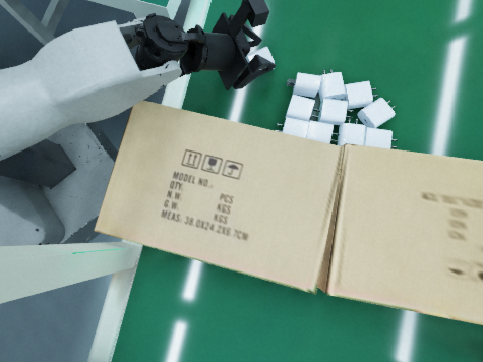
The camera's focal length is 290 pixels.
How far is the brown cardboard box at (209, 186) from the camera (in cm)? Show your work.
Actual size ~ 37.6 cm
Edge pixels: (114, 160), (330, 221)
Size in the image = sqrt((330 - 114)**2 + (221 - 160)**2) = 224 px
Depth = focal length * actual size / size in the image = 290 * 37.6 / 224 = 48.7 cm
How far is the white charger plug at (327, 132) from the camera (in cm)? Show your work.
Actual size ~ 5.8 cm
Edge pixels: (308, 129), (338, 135)
Size in the image = sqrt((338 - 308)**2 + (135 - 129)**2) = 31 px
Depth = focal length * actual size / size in the image = 290 * 5.8 / 31 = 54.3 cm
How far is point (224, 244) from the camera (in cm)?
47.6
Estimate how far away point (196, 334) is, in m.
0.523
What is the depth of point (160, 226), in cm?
48.9
